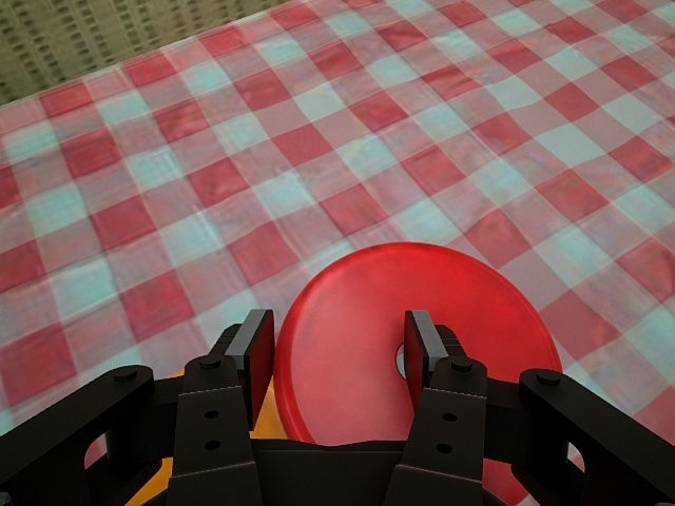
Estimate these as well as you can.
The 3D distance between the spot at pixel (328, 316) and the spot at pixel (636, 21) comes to 40 centimeters.
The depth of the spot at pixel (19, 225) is 28 centimeters.
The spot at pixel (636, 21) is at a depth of 39 centimeters.
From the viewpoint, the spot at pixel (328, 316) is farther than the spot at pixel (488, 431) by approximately 6 centimeters.
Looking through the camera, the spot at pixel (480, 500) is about 6 centimeters away.
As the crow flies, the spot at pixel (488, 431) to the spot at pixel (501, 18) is 38 centimeters.
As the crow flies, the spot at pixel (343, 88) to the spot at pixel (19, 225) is 23 centimeters.
